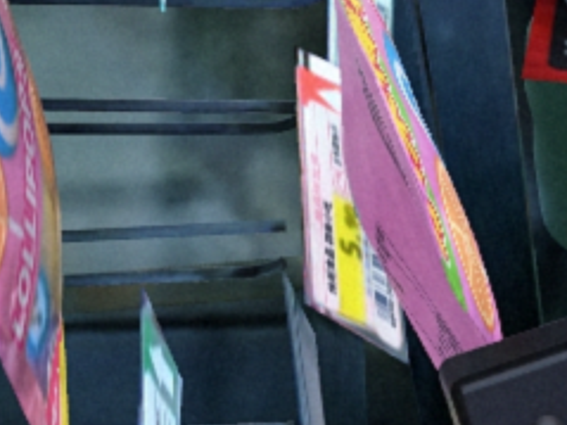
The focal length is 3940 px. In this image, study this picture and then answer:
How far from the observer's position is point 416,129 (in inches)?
43.54

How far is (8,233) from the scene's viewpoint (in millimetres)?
1138

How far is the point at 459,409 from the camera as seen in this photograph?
102.2 centimetres

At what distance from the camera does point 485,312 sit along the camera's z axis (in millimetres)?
1107

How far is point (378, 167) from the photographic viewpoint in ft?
3.801

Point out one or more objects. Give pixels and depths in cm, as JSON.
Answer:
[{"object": "candy packet", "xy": [387, 188], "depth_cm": 115.6}]

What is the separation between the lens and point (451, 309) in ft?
3.743

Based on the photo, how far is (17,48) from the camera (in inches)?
46.83
